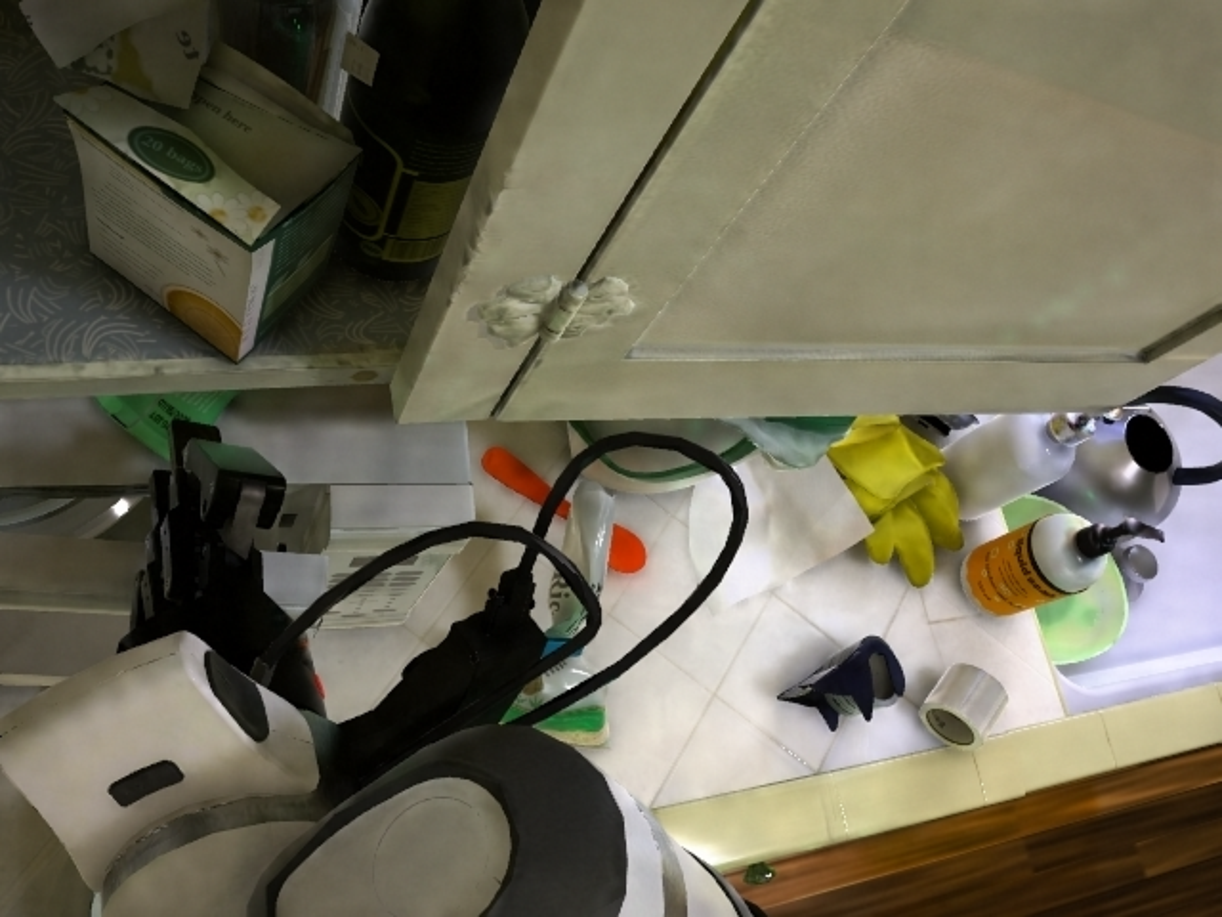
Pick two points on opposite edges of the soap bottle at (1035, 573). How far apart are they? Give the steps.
Actual size ~ 6.7 cm
Opposite edges: (1015, 529), (1048, 601)
Apparent size = sqrt((1048 - 1015)**2 + (601 - 529)**2) = 79 px
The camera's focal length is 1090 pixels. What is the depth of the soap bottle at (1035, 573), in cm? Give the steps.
Depth = focal length * actual size / apparent size = 1090 * 6.7 / 79 = 92.4 cm
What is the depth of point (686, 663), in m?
0.89
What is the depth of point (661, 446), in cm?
38.1
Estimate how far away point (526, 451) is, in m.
0.91
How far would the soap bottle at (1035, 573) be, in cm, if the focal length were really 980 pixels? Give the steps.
Depth = focal length * actual size / apparent size = 980 * 6.7 / 79 = 83.1 cm
